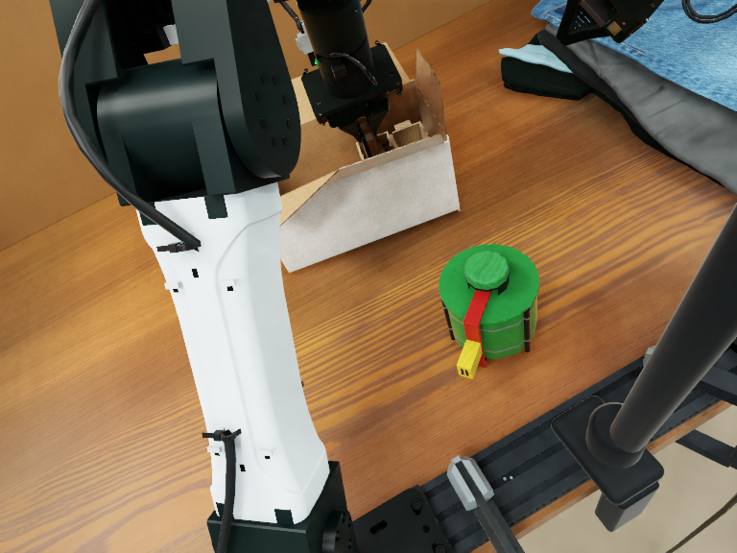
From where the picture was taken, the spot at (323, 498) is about 30.8 centimeters away.
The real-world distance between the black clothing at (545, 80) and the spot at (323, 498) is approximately 68.8 centimeters.
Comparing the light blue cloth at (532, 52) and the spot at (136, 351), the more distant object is the light blue cloth at (532, 52).
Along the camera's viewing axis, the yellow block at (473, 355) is 45.7 centimeters out.
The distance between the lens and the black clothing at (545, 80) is 74.7 centimeters.
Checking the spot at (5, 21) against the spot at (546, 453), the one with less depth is the spot at (546, 453).
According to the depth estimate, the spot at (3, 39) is 69.6 centimeters from the camera.
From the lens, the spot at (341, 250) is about 65.0 centimeters away.
